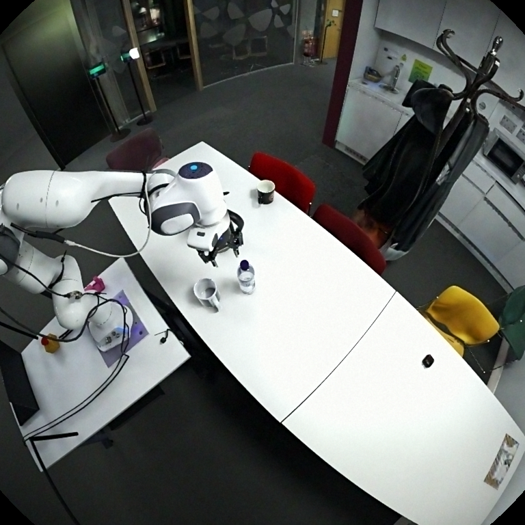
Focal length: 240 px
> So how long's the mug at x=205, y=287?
Approximately 0.123 m.
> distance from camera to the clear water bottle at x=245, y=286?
It's roughly 0.881 m from the lens.
